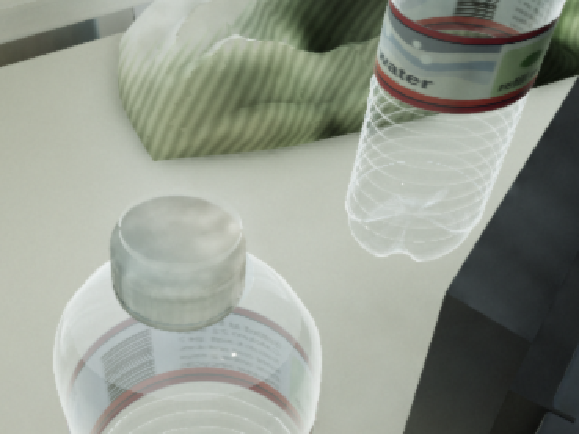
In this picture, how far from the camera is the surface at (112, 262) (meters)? Roughly 0.176 meters from the viewpoint.
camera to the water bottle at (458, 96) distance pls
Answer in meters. Its depth is about 0.348 meters.
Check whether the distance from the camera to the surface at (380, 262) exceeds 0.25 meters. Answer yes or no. yes
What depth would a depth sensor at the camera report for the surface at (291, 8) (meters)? 0.500 meters or so.
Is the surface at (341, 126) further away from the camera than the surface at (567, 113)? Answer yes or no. yes
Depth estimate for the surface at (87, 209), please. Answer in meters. Somewhere near 0.445 meters.
